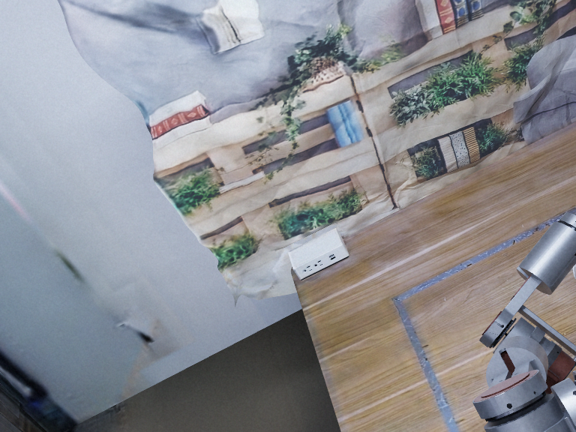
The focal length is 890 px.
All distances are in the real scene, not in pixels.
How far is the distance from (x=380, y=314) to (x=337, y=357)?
14.2 cm

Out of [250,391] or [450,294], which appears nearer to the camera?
[450,294]

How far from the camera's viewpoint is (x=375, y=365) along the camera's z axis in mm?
1949

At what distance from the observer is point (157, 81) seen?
1.882 m

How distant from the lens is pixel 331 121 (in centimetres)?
202.4

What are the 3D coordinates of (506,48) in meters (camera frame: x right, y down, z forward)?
(0.494, -0.378, 2.003)

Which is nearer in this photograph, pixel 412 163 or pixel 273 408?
pixel 412 163

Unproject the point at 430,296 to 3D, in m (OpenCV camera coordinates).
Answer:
(0.323, 0.183, 2.018)

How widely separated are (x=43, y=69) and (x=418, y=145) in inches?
46.65

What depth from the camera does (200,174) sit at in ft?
6.724

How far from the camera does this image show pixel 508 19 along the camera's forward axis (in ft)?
6.429

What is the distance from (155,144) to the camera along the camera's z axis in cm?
197.6

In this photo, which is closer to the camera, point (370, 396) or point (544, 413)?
point (544, 413)

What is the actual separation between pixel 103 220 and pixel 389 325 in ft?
4.299

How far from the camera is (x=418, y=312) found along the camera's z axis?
2.000 metres

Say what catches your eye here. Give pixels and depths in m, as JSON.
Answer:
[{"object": "white box", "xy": [304, 262], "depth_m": 2.200}]

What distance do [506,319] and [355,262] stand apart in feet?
2.454

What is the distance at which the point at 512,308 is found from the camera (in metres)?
1.488
